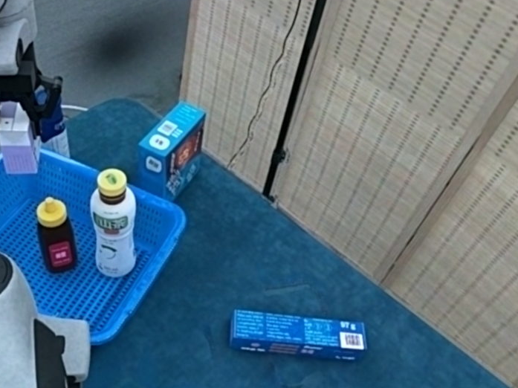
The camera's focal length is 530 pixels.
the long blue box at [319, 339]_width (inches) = 2.4
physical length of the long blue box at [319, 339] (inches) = 8.6
